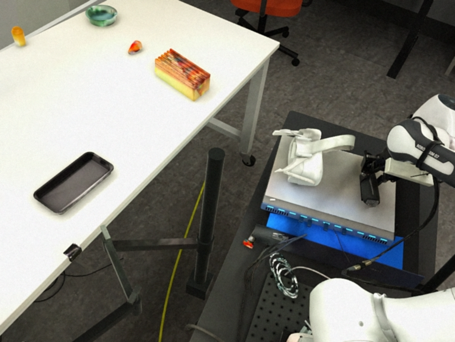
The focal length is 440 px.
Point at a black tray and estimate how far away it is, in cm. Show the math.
Position in the image: (62, 182)
Edges: (44, 206), (102, 158)
Apparent size = √((102 - 44)² + (206 - 158)²) = 75 px
True size ≈ 23.5 cm
Depth = focal length × true size / apparent size = 440 × 23.5 / 75 = 137.9 cm
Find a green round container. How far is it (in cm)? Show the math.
Position in the image: (105, 12)
Edges: (86, 15), (116, 15)
Apparent size = 116 - 86 = 30 px
True size ≈ 12.8 cm
Depth = focal length × true size / apparent size = 440 × 12.8 / 30 = 187.7 cm
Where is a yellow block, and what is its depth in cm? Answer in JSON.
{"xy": [197, 93], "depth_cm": 166.8}
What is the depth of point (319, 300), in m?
0.777
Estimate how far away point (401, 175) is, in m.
1.115
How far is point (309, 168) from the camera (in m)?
1.249
